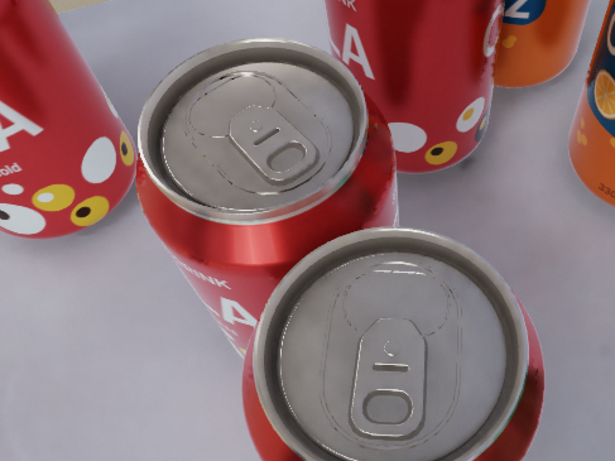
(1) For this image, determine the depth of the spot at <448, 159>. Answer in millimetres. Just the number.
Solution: 271
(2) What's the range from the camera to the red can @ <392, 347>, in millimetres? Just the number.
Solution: 129
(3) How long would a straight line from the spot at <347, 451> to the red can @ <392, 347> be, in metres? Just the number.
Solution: 0.021
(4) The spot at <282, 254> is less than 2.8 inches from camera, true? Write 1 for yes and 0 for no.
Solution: 0
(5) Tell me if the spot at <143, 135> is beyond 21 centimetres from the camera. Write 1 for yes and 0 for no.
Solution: 0
